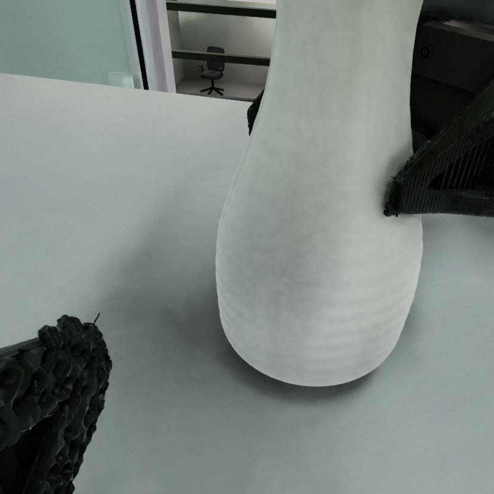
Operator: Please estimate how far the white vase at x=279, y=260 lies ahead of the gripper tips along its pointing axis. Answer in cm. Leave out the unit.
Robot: 7.7
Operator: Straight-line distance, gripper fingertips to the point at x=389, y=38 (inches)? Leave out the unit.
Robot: 4.1
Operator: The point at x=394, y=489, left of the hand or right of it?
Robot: right
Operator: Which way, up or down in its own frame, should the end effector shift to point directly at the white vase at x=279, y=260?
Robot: down
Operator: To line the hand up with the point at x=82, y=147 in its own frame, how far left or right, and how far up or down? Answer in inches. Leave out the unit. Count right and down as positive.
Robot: [-8.0, 0.9]
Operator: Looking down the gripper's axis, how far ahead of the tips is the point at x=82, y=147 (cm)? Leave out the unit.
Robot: 36.0
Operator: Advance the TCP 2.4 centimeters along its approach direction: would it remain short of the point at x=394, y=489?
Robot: yes
